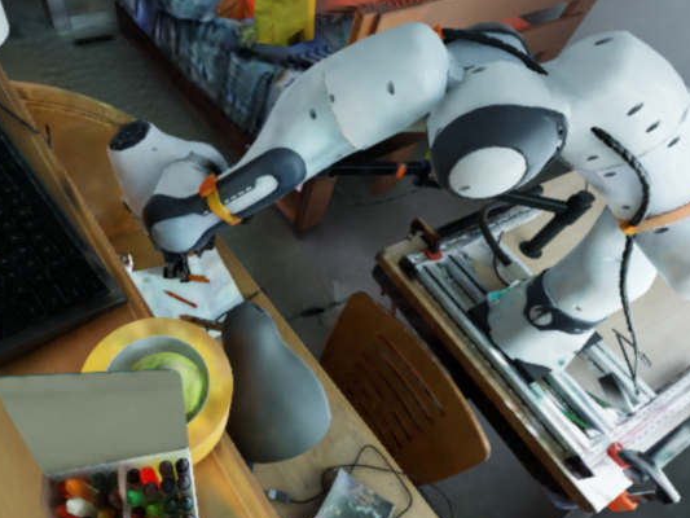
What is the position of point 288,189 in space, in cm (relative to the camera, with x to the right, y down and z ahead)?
(-8.3, -8.1, 52.1)

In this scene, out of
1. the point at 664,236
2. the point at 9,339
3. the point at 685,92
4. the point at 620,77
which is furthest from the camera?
the point at 664,236

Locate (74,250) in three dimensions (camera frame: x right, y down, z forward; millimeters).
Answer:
(-262, -9, 349)

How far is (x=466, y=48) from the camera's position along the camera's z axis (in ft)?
1.713

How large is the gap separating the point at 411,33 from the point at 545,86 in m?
0.145

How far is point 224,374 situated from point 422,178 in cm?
75.5

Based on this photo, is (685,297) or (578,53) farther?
(685,297)

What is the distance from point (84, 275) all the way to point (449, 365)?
2.566 ft

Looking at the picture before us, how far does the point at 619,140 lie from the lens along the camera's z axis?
1.675 ft

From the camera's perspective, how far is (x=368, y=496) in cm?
68.1

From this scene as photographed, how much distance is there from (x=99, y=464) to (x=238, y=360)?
21.4 cm

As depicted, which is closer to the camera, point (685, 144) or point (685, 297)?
point (685, 144)

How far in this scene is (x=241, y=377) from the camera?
15.13 inches

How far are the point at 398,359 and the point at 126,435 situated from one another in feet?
2.570

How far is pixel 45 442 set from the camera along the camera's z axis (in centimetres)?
15.2

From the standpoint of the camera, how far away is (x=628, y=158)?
1.676 ft

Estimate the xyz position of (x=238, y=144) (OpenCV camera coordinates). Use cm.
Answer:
(-59.3, -57.4, 214.0)

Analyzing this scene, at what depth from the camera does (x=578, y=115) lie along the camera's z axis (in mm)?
495

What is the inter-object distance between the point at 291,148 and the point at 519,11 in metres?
1.822

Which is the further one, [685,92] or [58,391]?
[685,92]

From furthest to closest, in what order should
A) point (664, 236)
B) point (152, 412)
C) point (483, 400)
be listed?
1. point (483, 400)
2. point (664, 236)
3. point (152, 412)

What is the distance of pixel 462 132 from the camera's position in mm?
462

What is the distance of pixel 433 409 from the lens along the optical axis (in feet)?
2.842
